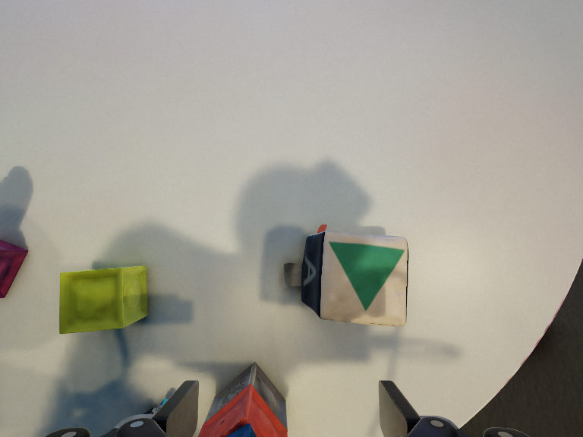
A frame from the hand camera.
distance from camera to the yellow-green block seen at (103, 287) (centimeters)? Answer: 27cm.
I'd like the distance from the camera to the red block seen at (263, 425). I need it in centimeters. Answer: 23cm.
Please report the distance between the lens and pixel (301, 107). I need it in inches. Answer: 14in.
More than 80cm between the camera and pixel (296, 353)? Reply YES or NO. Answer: NO.
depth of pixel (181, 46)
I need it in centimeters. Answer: 35cm.
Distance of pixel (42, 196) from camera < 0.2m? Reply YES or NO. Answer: NO.
